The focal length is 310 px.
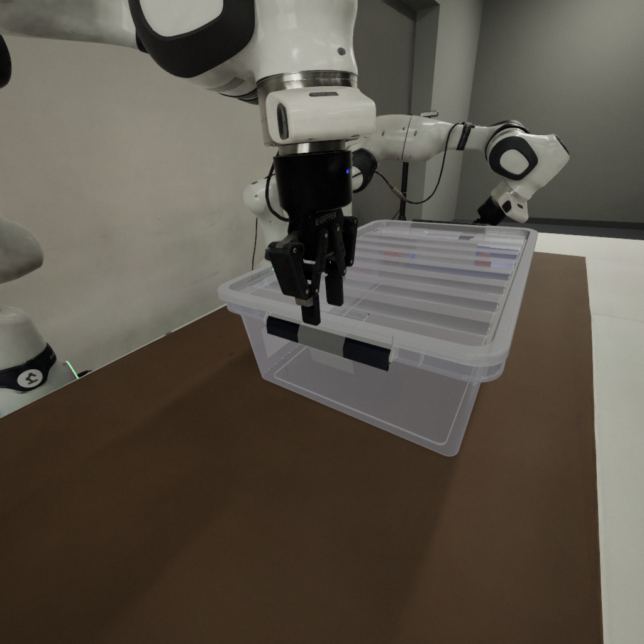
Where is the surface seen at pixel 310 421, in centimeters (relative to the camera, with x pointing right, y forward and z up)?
(-1.7, 47.6, -15.1)

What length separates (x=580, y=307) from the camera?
721 mm

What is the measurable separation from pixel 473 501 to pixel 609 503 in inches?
5.80

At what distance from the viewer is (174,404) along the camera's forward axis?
0.530 m

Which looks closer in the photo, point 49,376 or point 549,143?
point 49,376

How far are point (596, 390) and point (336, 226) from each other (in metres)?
0.500

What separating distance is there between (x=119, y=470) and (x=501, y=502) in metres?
0.480

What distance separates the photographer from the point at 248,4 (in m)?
0.221

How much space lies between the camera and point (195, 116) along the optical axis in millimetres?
1274

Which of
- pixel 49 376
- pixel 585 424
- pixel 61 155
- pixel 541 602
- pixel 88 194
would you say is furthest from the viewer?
pixel 88 194

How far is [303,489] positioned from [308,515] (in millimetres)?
32

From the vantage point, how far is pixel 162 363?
2.094ft

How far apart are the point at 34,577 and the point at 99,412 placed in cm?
24.7

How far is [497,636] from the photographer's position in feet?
0.848

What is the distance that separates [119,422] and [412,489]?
1.483 feet

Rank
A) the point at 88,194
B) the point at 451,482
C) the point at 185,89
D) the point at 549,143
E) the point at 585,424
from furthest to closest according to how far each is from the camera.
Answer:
1. the point at 185,89
2. the point at 88,194
3. the point at 549,143
4. the point at 585,424
5. the point at 451,482

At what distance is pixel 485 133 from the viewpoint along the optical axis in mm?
856

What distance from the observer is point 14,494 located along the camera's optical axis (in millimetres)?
402

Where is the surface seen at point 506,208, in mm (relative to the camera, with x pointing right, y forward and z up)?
(492, 834, 302)

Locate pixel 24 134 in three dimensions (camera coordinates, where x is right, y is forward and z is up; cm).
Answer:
(-85.1, 89.4, 53.5)

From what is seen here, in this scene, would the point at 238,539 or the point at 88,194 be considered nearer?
the point at 238,539

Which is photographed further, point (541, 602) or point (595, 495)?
point (595, 495)

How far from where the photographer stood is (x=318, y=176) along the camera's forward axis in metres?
0.274
